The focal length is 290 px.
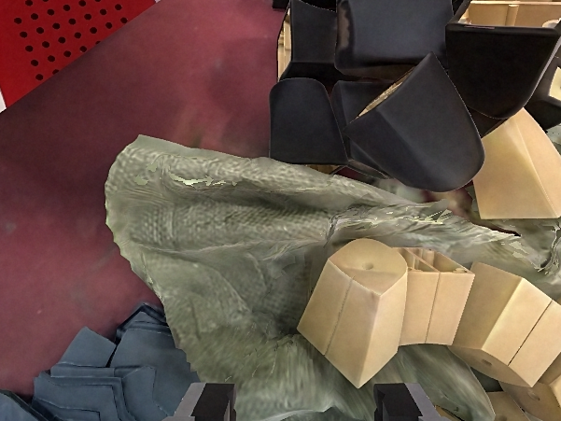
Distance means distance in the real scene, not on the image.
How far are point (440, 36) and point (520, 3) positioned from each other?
1.70 inches

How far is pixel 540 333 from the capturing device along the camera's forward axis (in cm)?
21.6

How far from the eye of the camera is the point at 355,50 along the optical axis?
170 millimetres

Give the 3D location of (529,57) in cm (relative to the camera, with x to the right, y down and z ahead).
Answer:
(13.8, -8.5, 13.6)

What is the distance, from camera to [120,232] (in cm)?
19.9

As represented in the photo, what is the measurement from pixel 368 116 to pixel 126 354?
23.4 centimetres

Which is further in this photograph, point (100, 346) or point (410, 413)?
point (100, 346)

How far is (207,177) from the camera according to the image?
0.581 ft

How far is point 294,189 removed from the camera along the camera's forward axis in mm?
185

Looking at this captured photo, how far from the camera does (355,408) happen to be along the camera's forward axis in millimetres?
213

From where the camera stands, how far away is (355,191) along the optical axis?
18.6 centimetres

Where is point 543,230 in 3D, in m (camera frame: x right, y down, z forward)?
(0.242, 0.013, 0.257)

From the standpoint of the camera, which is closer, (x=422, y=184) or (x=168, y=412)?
(x=422, y=184)

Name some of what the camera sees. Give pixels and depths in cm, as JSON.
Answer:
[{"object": "beige tapered block", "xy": [366, 294], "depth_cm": 19.2}]

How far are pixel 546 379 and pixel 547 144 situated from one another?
17.2 centimetres

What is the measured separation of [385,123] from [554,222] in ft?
0.686

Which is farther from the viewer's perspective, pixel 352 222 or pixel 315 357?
pixel 315 357

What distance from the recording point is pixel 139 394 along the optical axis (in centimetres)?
23.2
